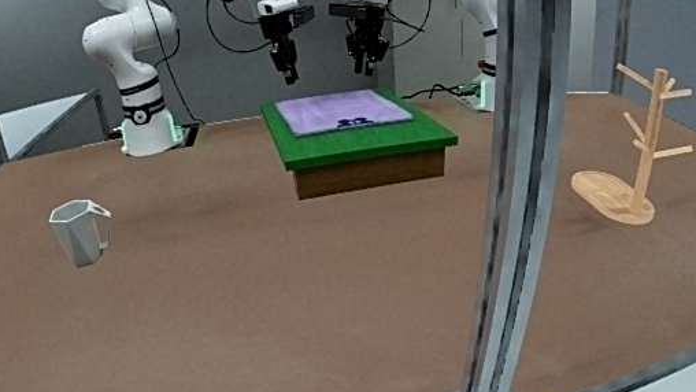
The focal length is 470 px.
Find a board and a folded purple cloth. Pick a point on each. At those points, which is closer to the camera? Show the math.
Board: pixel (410, 161), depth ≈ 95.7 cm
Folded purple cloth: pixel (333, 106), depth ≈ 115.4 cm
Depths: 95.7 < 115.4
Answer: board
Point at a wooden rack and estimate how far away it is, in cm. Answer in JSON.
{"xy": [622, 210], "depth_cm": 78.8}
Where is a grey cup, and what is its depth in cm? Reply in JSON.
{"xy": [67, 226], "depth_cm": 73.4}
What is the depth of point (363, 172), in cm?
94.5
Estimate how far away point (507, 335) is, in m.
0.420
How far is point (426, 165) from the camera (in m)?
0.971
